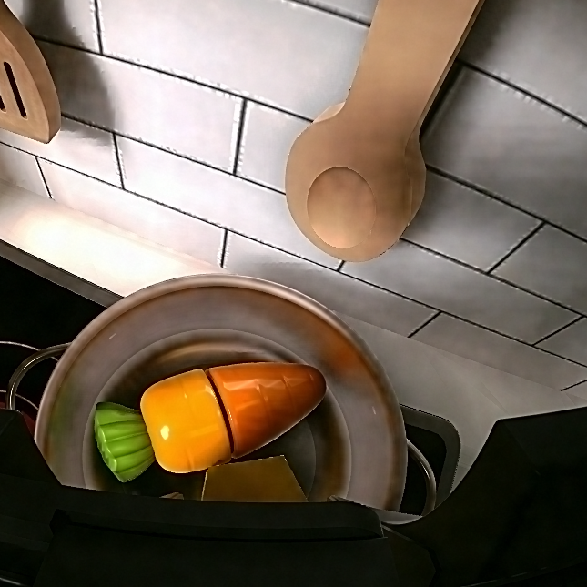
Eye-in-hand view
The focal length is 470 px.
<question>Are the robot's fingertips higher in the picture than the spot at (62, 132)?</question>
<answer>No</answer>
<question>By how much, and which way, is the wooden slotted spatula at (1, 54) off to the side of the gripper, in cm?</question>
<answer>Left 7.3 cm</answer>
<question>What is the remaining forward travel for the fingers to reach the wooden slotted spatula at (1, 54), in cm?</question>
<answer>1.8 cm</answer>
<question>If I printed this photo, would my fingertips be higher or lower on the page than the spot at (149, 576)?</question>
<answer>Higher</answer>
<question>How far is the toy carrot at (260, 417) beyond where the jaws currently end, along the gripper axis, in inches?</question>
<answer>1.0 in</answer>
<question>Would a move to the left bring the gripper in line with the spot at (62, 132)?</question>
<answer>Yes</answer>
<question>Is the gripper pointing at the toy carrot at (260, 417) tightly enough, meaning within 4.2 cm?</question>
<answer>Yes</answer>
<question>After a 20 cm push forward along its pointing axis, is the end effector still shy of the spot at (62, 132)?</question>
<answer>No</answer>
